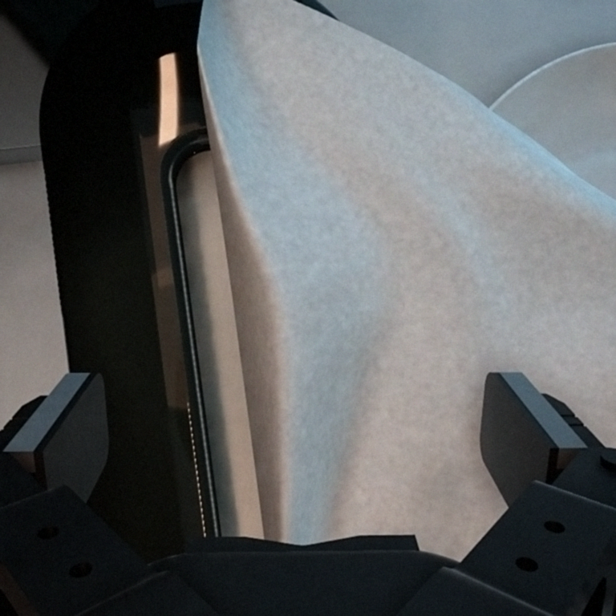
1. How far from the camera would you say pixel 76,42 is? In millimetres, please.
About 217 millimetres from the camera.
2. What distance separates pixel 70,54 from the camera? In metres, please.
0.22 metres or so.
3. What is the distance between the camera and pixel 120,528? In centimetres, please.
Roughly 21 centimetres.
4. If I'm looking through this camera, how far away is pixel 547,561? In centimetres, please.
Roughly 8 centimetres.
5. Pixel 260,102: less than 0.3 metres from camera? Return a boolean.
true
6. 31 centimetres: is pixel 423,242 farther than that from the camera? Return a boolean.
false
